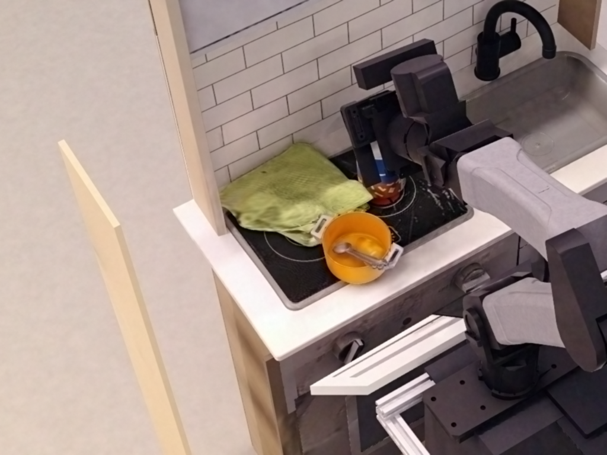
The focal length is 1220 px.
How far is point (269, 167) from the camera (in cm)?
164.1
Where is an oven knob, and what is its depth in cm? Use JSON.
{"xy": [341, 348], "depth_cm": 152.0}
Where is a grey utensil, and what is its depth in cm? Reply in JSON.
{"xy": [339, 247], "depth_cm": 154.6}
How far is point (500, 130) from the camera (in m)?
1.23
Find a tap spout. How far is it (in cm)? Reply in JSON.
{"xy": [547, 42], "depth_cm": 160.9}
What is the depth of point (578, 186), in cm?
159.4
